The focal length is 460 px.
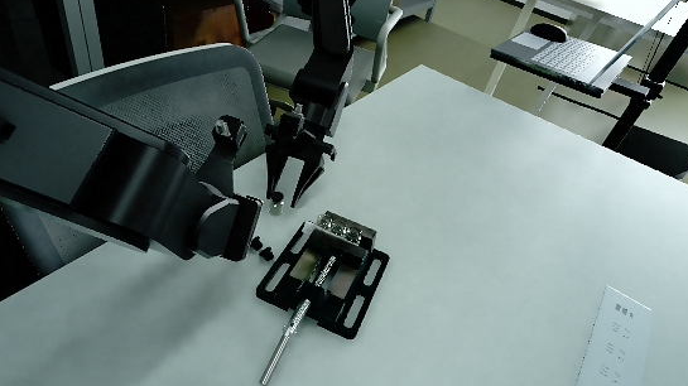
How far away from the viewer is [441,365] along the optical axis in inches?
21.18

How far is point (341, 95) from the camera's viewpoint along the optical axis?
2.158 feet

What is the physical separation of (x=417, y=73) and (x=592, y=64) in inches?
16.25

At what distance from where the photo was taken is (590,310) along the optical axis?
2.131 feet

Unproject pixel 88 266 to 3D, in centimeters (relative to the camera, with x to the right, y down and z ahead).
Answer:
(-31.0, 9.0, 55.0)

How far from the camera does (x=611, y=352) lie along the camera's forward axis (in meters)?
0.596

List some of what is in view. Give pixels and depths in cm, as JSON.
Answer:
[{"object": "light grey flat strip", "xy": [610, 384], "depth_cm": 55.9}, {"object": "laptop", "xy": [529, 51], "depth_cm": 110.7}, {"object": "computer mouse", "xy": [545, 32], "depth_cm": 119.0}, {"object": "black bench vise", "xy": [293, 290], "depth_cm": 55.2}]

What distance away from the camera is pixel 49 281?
1.722ft

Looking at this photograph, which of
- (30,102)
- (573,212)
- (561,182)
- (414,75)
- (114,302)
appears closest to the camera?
(30,102)

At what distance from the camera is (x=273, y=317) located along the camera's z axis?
0.545 m

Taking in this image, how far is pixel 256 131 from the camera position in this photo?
0.782 meters

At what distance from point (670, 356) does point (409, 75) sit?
78.9 cm

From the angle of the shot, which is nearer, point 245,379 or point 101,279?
point 245,379

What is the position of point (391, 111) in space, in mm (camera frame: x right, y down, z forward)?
(103, -175, 983)

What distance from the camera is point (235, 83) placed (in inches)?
28.86

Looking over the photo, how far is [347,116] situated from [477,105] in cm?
34.8

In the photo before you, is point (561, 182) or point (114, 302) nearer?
point (114, 302)

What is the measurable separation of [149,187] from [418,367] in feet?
1.231
